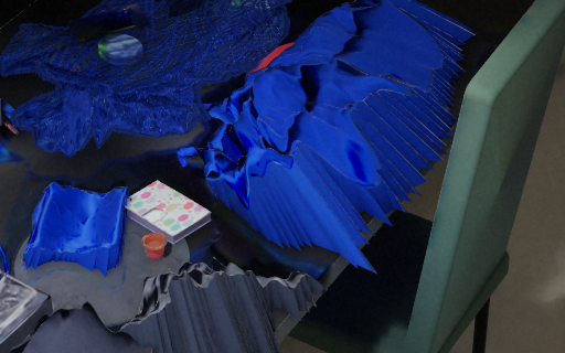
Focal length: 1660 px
the round spool at pixel 127,46 camera depth (m) = 3.68
the crumpled dark grey garment at pixel 168,307 depth (from camera) (m) = 2.94
the crumpled blue fabric at pixel 198,57 distance from viewpoint (m) = 3.67
distant one of the white dotted notebook at pixel 162,217, the thin rectangular slab at pixel 126,17 = thin rectangular slab
depth reading for the point at 236,75 (m) = 3.61
the round spool at pixel 127,46 → the crumpled blue fabric at pixel 198,57 length (m) = 0.16
est. distance the thin rectangular slab at pixel 126,17 to the white dotted notebook at pixel 162,217 (m) = 0.73
